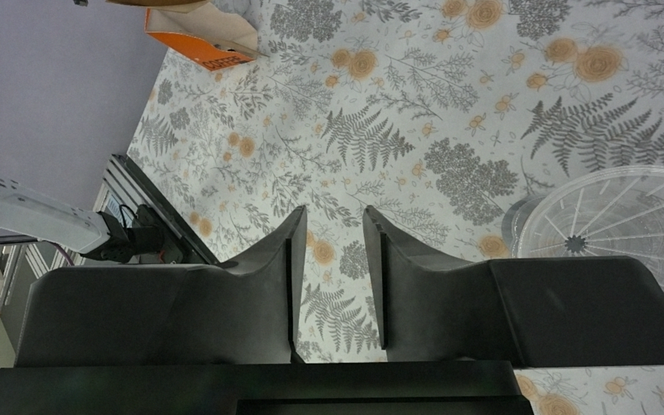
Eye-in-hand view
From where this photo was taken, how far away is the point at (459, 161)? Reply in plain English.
37.2 cm or so.

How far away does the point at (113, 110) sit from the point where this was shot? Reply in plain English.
Around 69.4 cm.

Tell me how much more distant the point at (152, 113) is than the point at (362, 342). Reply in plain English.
About 23.9 cm.

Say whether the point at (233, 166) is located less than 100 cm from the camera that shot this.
Yes

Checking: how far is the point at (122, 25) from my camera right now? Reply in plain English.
60.8 cm or so.

